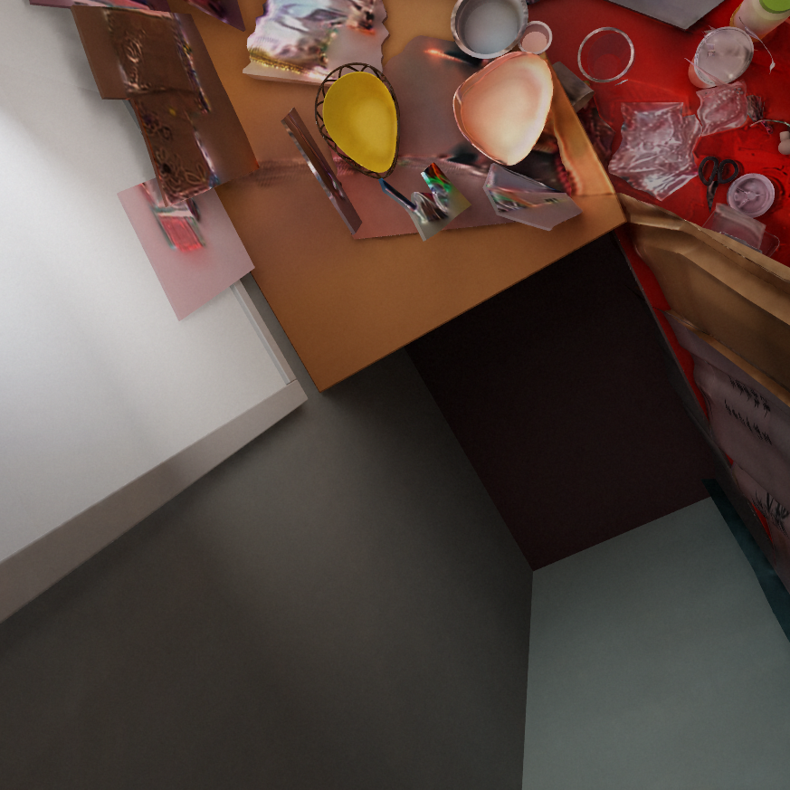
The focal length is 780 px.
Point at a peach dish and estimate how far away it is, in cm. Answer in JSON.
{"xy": [513, 106], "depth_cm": 139.9}
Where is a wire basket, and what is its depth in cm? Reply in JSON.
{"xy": [366, 109], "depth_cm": 145.0}
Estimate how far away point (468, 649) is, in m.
1.62
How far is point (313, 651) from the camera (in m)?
1.10
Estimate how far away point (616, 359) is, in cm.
226.4
